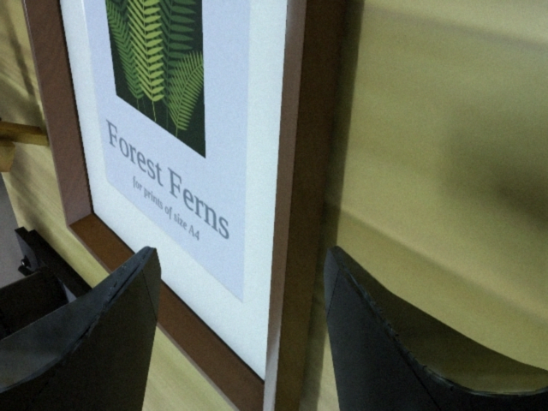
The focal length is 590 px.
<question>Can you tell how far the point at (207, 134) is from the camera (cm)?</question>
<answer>Somewhere near 27.5 centimeters.</answer>
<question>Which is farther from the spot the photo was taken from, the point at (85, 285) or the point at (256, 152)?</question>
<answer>I'd go with the point at (85, 285).</answer>
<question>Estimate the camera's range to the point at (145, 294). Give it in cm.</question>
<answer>13.2 centimeters from the camera.</answer>
